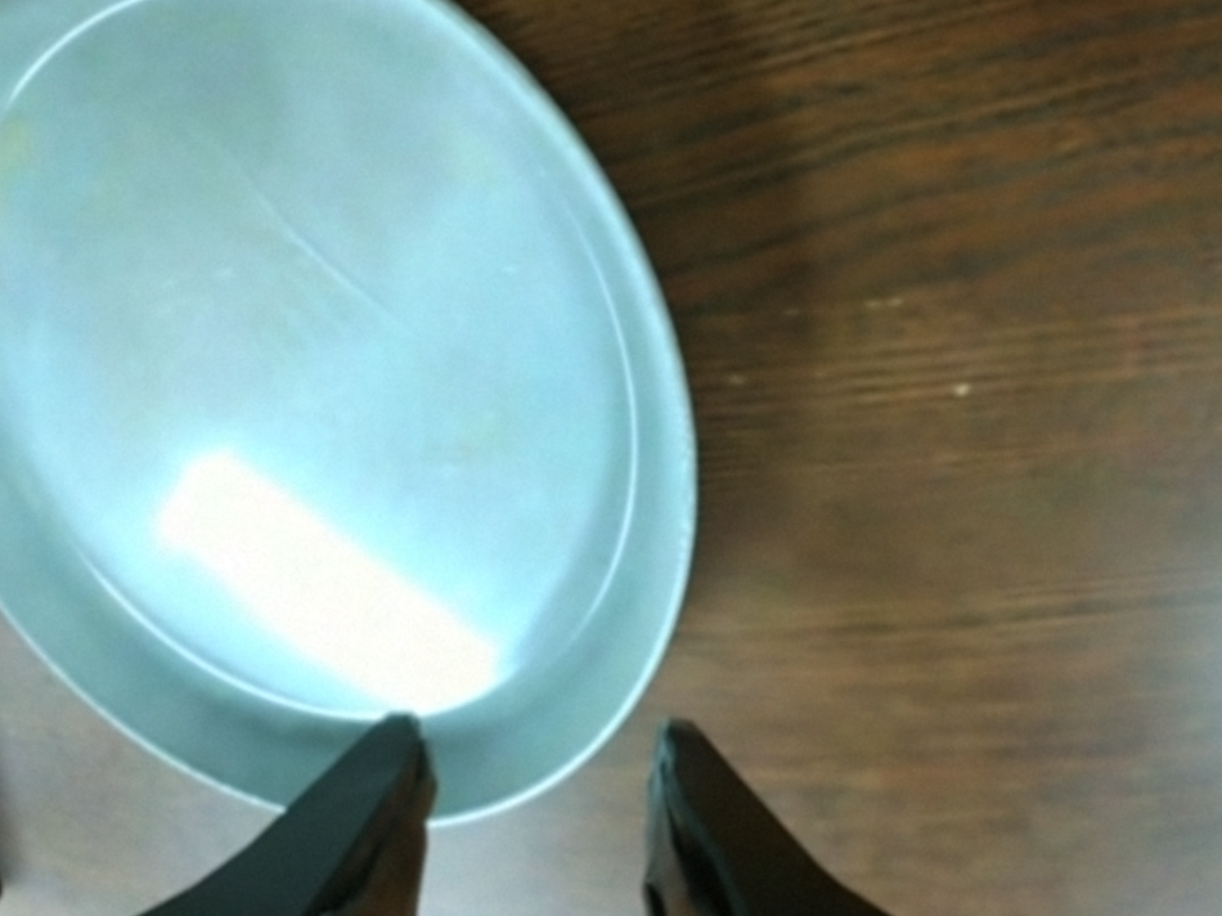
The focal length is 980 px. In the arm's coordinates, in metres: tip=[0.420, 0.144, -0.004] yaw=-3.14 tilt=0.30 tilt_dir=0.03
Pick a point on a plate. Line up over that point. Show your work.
Plate: pixel (380, 442)
Going straight down, the gripper lands at: (672, 491)
Offset right in the picture ≈ -0.056 m
Offset up in the picture ≈ -0.005 m, ignoring height (the point only appears above the landing spot because of the viewpoint)
Picture right, in the arm's axes = (cos(yaw), sin(yaw)) = (cos(-3.14), sin(-3.14)) = (-1.000, -0.002)
Picture up, in the arm's axes = (-sin(yaw), cos(yaw)) = (0.002, -1.000)
Move = offset right × picture right + offset up × picture up = -0.056 × (-1.000, -0.002) + (-0.005) × (0.002, -1.000) = (0.056, 0.005) m
Goal = tip + move = (0.420, 0.144) + (0.056, 0.005) = (0.476, 0.149) m
Distance to move = √(0.056² + 0.005²) = 0.056 m
Already lined up (within 0.02 m)? 0.056 ≥ 0.02, so no
